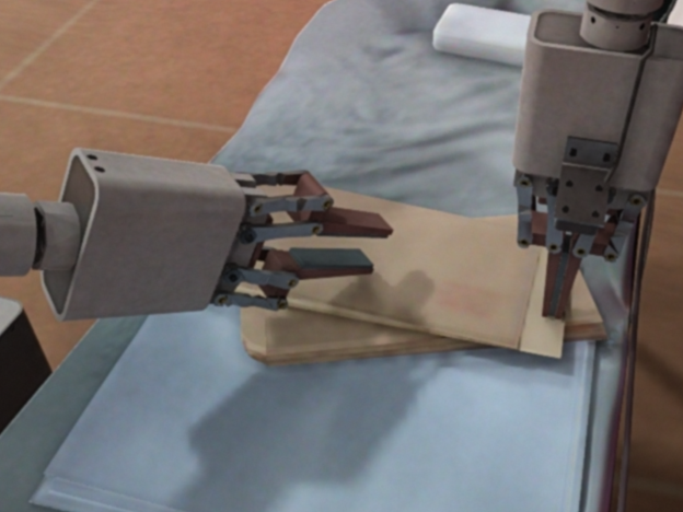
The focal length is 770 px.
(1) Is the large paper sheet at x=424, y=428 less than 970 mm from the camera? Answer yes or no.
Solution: yes
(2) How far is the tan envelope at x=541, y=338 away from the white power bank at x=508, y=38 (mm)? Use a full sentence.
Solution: The actual distance between the tan envelope at x=541, y=338 and the white power bank at x=508, y=38 is close to 390 mm.
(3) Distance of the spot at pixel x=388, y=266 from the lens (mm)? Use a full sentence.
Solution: The z-distance from the camera to the spot at pixel x=388, y=266 is 554 mm.
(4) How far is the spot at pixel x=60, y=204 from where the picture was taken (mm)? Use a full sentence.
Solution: The range from the camera to the spot at pixel x=60, y=204 is 397 mm.
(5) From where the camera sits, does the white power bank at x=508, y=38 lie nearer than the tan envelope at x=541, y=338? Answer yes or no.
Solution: no
